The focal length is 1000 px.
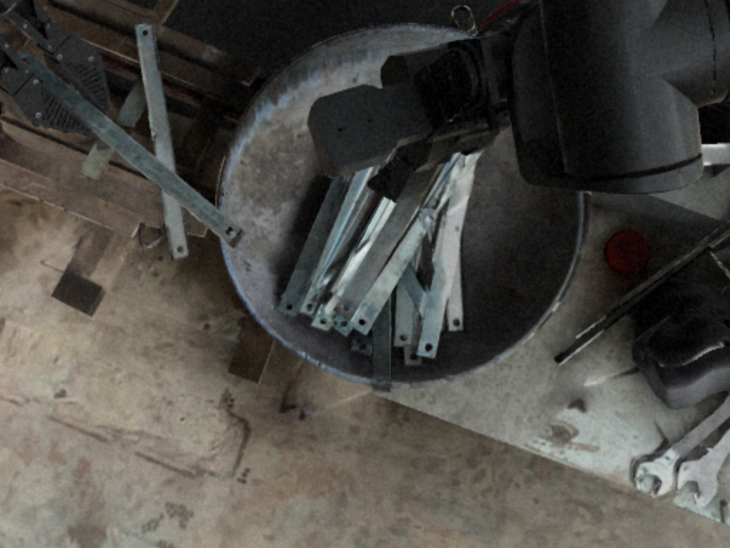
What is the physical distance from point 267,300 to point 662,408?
39.6 cm

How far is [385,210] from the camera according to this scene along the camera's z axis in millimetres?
930

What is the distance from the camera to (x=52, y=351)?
165.0 centimetres

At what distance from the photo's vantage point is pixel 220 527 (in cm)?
160.8

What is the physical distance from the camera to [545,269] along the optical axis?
93.3 cm

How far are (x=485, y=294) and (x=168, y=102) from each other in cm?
62.3

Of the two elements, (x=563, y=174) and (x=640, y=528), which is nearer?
(x=563, y=174)

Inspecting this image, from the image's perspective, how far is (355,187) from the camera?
94.3 cm

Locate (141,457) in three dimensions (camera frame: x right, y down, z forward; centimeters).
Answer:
(-35.8, 29.4, 162.5)

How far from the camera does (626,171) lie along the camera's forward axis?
0.53 m

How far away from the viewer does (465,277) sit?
0.98 m

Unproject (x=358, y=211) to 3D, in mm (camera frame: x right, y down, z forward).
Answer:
(-6, -58, 937)

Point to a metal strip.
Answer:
(362, 251)

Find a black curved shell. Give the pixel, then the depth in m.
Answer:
[713,344], 0.860 m

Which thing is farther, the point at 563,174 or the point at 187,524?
the point at 187,524

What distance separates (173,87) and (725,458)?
0.66 meters

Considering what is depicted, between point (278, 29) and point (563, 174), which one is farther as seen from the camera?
point (278, 29)

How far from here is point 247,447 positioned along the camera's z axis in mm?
1627

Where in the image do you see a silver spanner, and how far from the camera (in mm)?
(673,458), 947 mm

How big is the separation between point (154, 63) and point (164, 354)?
74.1cm
